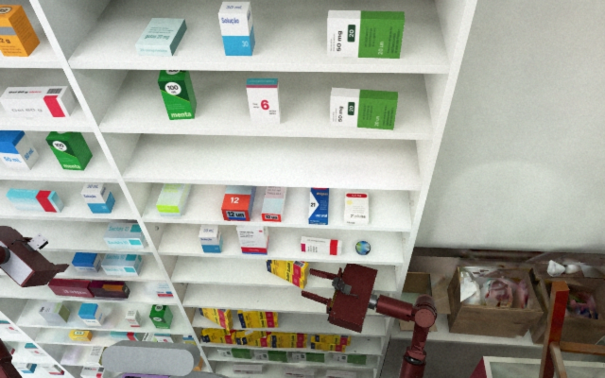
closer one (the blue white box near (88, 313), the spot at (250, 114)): The spot at (250, 114)
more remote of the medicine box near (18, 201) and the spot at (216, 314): The spot at (216, 314)
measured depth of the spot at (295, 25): 837 millimeters
